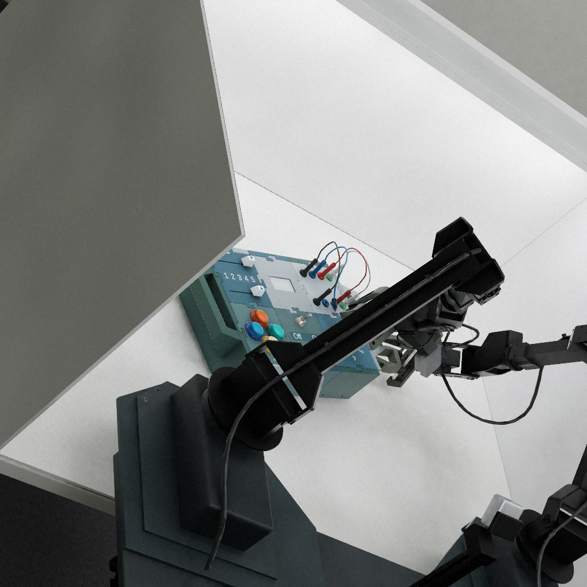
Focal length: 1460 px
> Which would the camera see as farther away: the spot at pixel x=172, y=499 or the spot at pixel x=241, y=259?
spot at pixel x=241, y=259
> Can you tell how far the spot at pixel x=558, y=27 is from the camera, in metres? Number only.
3.89
> For this image, determine the depth of the spot at pixel x=472, y=309. Use metres. Number only.
2.87
> Which has the lower depth value, the spot at pixel x=140, y=242 or the spot at pixel x=308, y=60?
spot at pixel x=140, y=242
